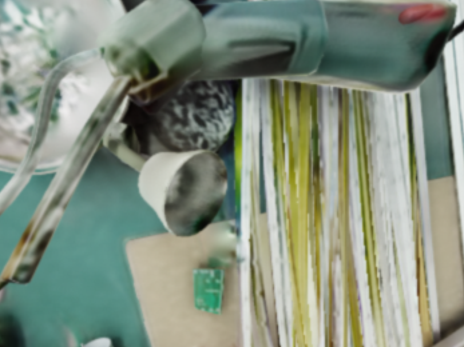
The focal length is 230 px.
Would you mind estimating how wide the green circuit board at (214, 296) is? [millimeters] Approx. 22 mm
